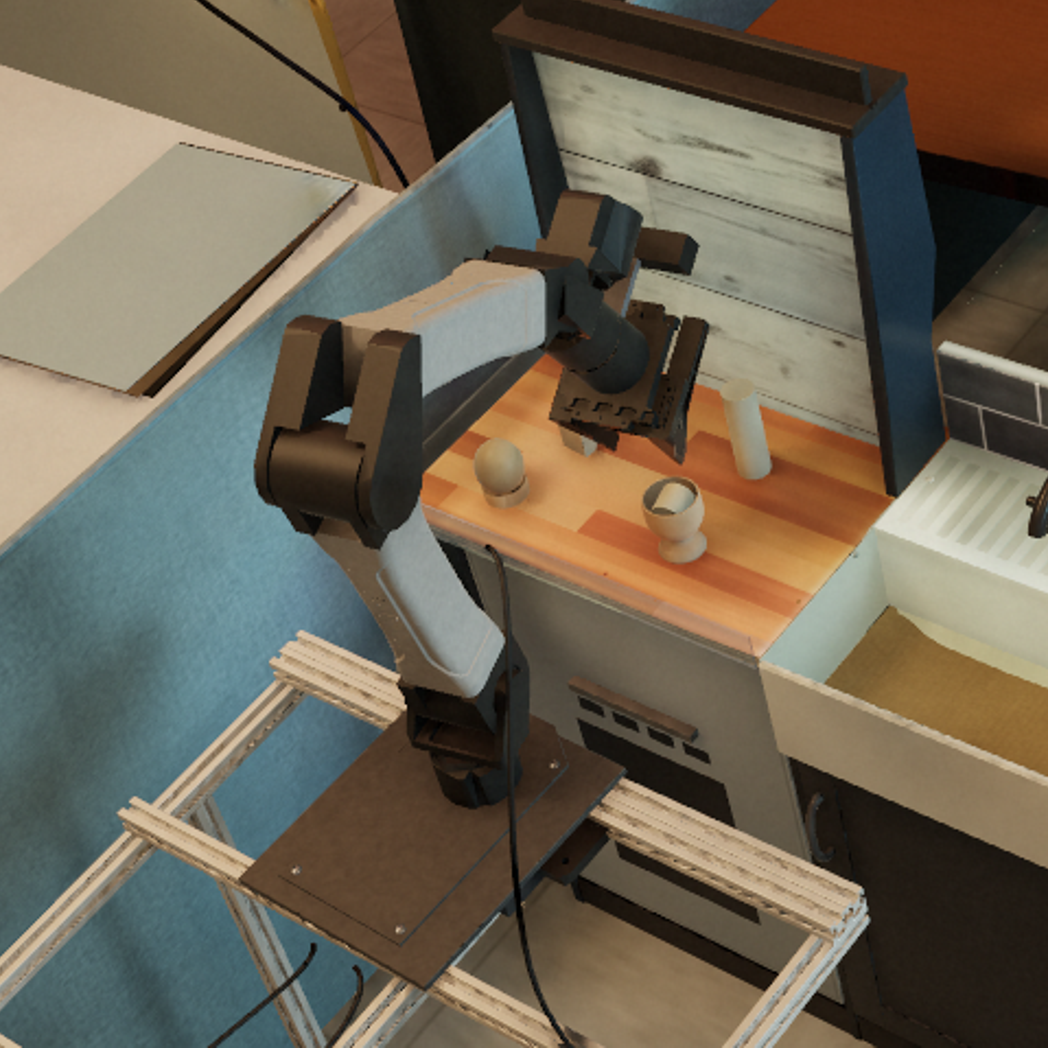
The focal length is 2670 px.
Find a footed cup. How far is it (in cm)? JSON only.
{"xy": [677, 539], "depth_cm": 216.3}
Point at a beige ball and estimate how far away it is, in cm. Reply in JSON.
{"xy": [502, 471], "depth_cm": 224.9}
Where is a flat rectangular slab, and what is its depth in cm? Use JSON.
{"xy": [90, 292], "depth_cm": 232.1}
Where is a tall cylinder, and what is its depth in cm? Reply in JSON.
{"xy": [749, 421], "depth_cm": 219.7}
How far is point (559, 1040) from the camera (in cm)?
180.1
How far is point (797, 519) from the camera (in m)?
2.20
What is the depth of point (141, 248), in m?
2.35
